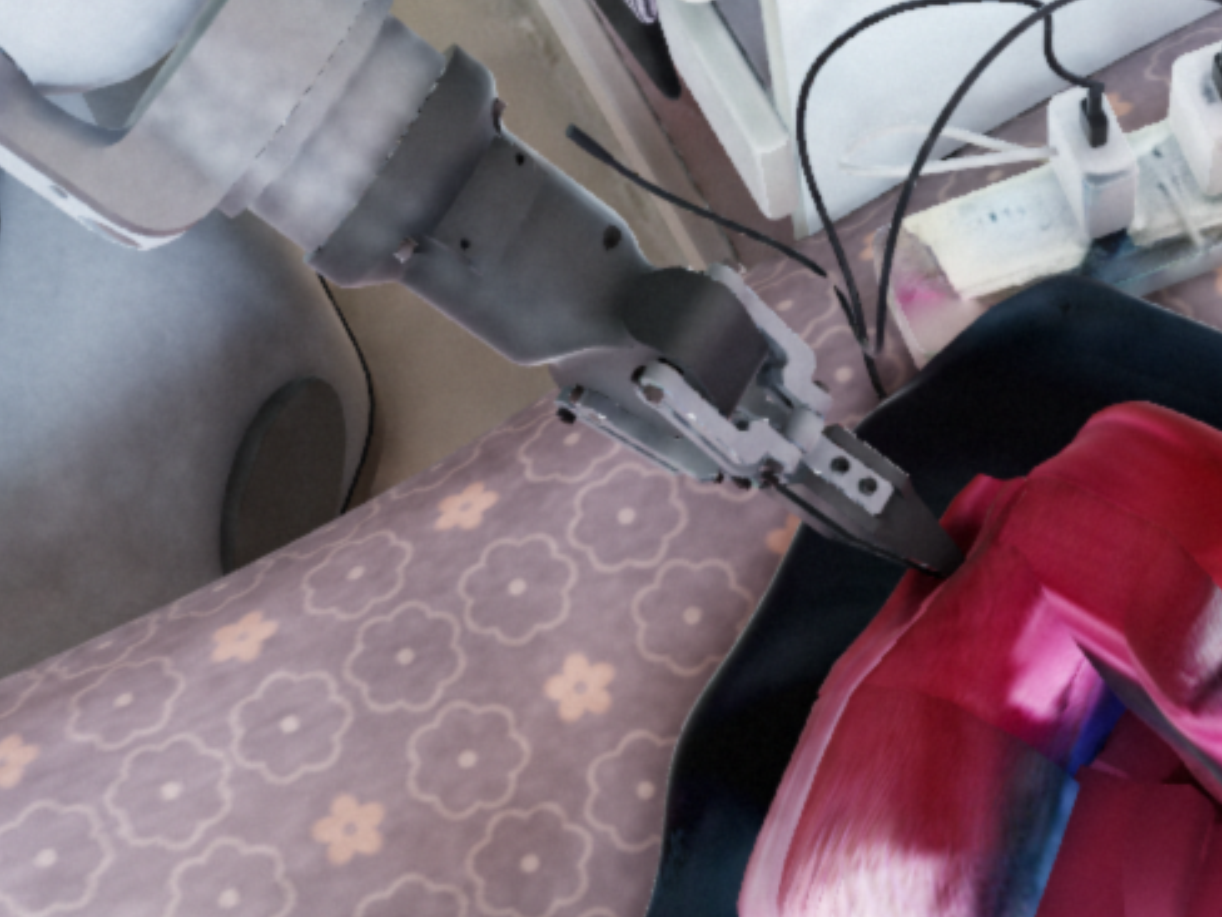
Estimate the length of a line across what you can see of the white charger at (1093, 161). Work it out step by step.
Physical size ≈ 5.4 cm
Opposite edges: (1062, 93), (1123, 227)
Size in pixels = sqrt((1123 - 1062)^2 + (227 - 93)^2) = 147 px
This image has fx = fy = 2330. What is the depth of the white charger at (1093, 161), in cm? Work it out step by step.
Depth = focal length * physical size / size in pixels = 2330 * 5.4 / 147 = 85.6 cm
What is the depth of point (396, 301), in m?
1.429
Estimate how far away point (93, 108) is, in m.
1.147
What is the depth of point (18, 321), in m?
1.109
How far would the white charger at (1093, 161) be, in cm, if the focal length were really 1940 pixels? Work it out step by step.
Depth = focal length * physical size / size in pixels = 1940 * 5.4 / 147 = 71.3 cm
